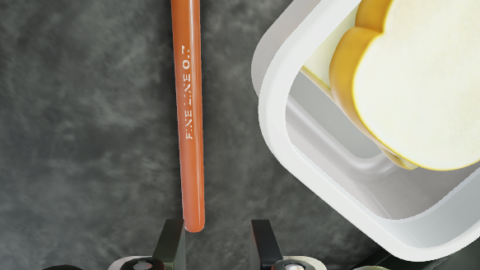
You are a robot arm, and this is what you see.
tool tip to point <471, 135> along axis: 3.0 cm
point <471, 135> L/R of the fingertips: Right
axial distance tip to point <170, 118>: 4.7 cm
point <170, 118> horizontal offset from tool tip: Left 2.3 cm
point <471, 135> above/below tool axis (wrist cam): Up 4.0 cm
